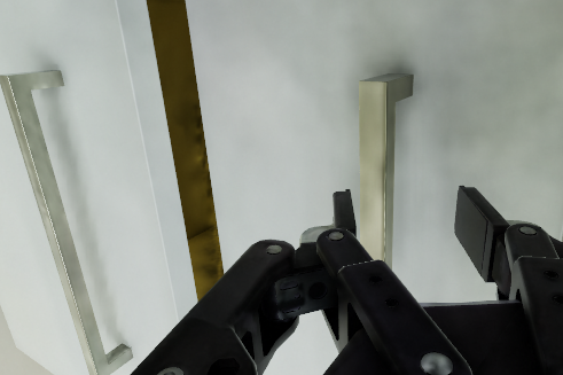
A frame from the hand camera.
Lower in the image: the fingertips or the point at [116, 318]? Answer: the point at [116, 318]
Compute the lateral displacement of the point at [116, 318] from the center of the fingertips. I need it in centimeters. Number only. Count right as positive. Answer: -20.7
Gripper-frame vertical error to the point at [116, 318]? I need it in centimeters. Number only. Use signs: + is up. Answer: -15.5
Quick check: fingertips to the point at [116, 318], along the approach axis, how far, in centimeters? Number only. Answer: 11.8
